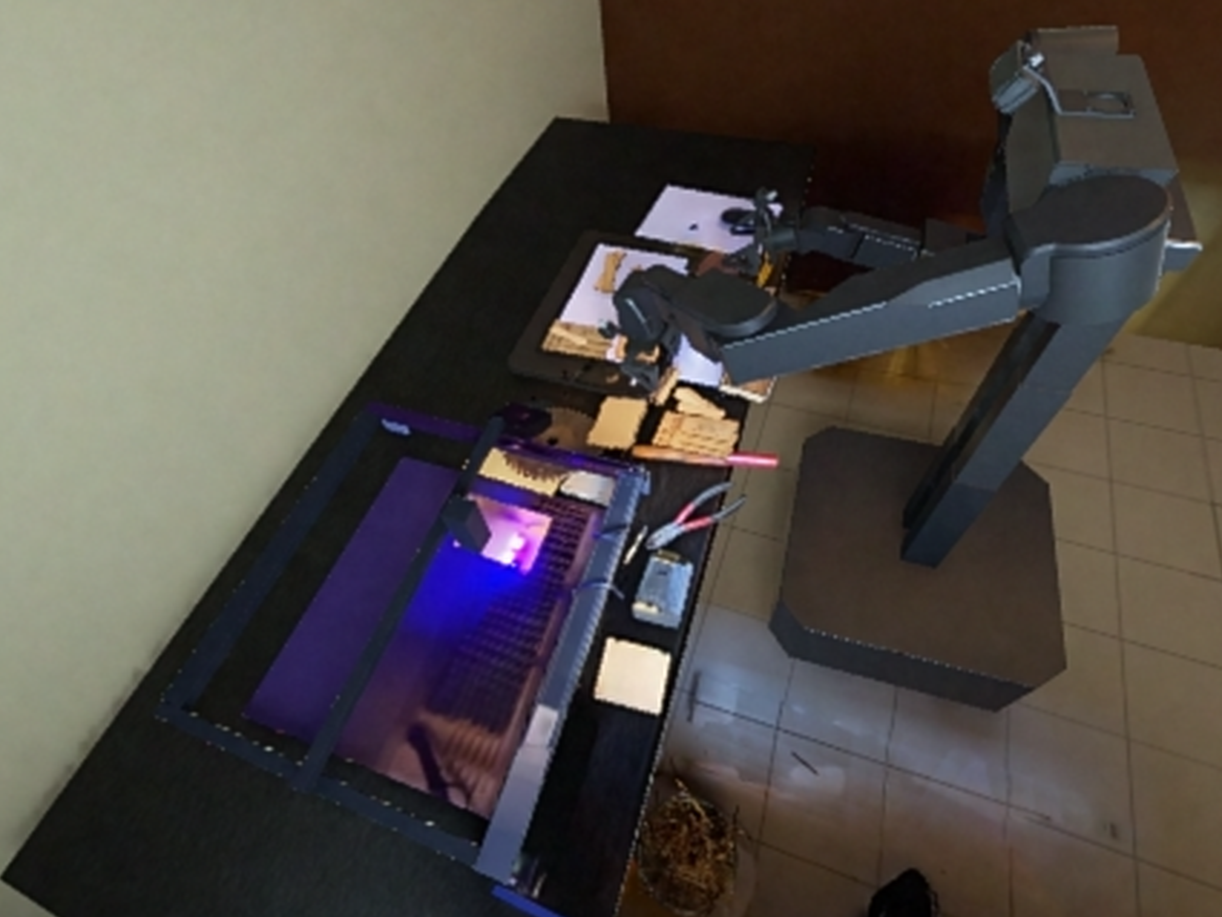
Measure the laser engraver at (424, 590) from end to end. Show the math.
Real span ≈ 63.2 cm
Opposite edges: (332, 799), (509, 402)
Span in pixels = sqrt((509 - 332)^2 + (799 - 402)^2) = 435 px
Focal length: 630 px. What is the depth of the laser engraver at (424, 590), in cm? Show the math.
Distance from the camera = focal length * real span / span in pixels = 630 * 63.2 / 435 = 91.5 cm
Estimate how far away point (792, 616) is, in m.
1.472
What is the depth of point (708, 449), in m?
1.108
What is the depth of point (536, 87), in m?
1.741
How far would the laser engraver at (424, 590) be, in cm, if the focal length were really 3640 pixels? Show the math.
Distance from the camera = focal length * real span / span in pixels = 3640 * 63.2 / 435 = 528.8 cm
